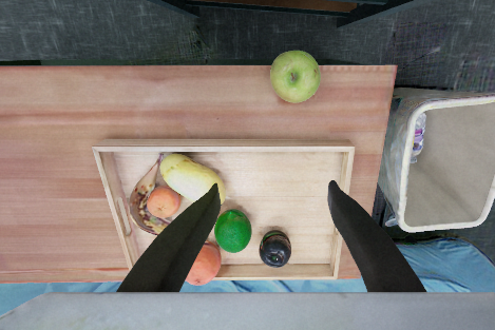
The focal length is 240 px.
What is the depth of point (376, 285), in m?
0.110
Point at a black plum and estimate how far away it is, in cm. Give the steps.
Location: (278, 246)
Edge pixels: (274, 230), (274, 267)
Size in the image = 267 - 230 = 37 px
Physical size ≈ 6.5 cm
Distance from the camera = focal length × physical size / size in the image = 240 × 6.5 / 37 = 42.2 cm
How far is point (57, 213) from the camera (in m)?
0.468
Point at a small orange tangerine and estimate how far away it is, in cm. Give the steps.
Location: (159, 198)
Edge pixels: (151, 192), (176, 212)
Size in the image = √((176 - 151)² + (212 - 192)²) = 32 px
Physical size ≈ 5.3 cm
Distance from the camera = focal length × physical size / size in the image = 240 × 5.3 / 32 = 39.8 cm
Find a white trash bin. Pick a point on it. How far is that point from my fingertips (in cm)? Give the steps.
Where the fingertips would meet: at (275, 195), depth ≈ 19.5 cm
White trash bin: at (421, 197), depth ≈ 69.3 cm
Ahead = object depth - fingertip depth = 69.3 - 19.5 = 49.8 cm
Right of the fingertips ≈ 40.7 cm
Down from the fingertips ≈ 9.7 cm
Straight-line distance = √(ahead² + right² + down²) = √(49.8² + 40.7² + 9.7²) = 65.0 cm
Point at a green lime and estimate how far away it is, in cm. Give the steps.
Location: (229, 224)
Edge pixels: (218, 245), (246, 217)
Size in the image = √((246 - 218)² + (245 - 217)²) = 40 px
Physical size ≈ 6.6 cm
Distance from the camera = focal length × physical size / size in the image = 240 × 6.6 / 40 = 39.6 cm
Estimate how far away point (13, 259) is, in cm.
51.0
